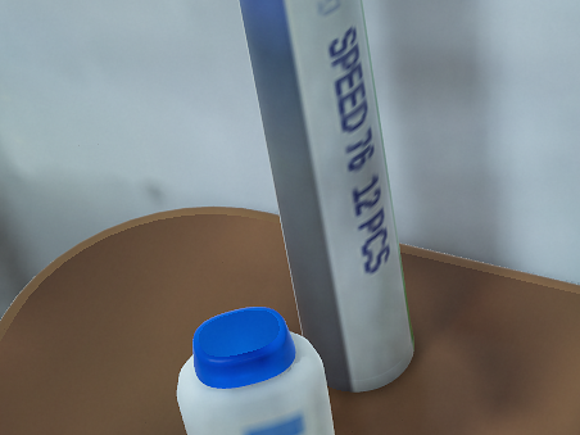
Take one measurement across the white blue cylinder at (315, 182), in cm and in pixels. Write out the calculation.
Physical size ~ 6.5 cm
Endpoints: (274, 191), (387, 169)
Apparent size = sqrt((387 - 274)**2 + (191 - 169)**2) = 115 px
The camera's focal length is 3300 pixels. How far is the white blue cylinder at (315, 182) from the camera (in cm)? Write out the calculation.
Distance from the camera = focal length * physical size / apparent size = 3300 * 6.5 / 115 = 186.5 cm
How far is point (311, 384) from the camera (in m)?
1.772
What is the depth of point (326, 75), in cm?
177.4
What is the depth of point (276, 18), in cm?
174.0
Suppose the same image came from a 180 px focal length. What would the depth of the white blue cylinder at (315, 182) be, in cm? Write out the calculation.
Distance from the camera = focal length * physical size / apparent size = 180 * 6.5 / 115 = 10.2 cm
